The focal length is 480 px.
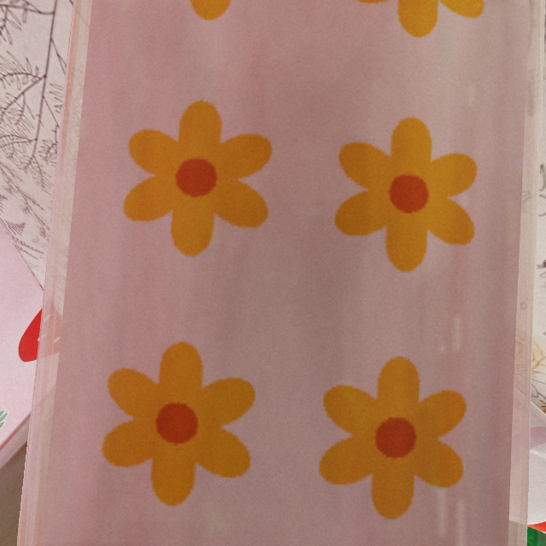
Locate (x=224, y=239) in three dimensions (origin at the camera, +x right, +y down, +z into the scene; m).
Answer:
(-0.004, -0.003, 0.044)

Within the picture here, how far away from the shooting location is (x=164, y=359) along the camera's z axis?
0.044 m

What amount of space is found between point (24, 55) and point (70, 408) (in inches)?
8.16

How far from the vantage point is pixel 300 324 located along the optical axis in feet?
0.144

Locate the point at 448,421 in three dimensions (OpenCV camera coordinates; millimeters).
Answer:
(16, 14, 45)

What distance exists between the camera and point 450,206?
0.046 meters

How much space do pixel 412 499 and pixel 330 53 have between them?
4.2 centimetres

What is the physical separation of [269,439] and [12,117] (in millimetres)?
265

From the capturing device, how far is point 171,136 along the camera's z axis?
0.148 feet

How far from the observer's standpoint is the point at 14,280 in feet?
1.763

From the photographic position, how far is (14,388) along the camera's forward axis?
0.658 meters

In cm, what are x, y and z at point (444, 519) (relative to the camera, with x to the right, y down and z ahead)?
(1.6, 2.3, 4.4)

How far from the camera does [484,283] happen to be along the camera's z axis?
4.7 cm

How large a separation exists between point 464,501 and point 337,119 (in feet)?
0.124

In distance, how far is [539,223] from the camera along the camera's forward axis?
14.6cm

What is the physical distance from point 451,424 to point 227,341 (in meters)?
0.022

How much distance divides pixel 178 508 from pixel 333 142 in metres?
0.036

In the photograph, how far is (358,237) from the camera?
0.146ft
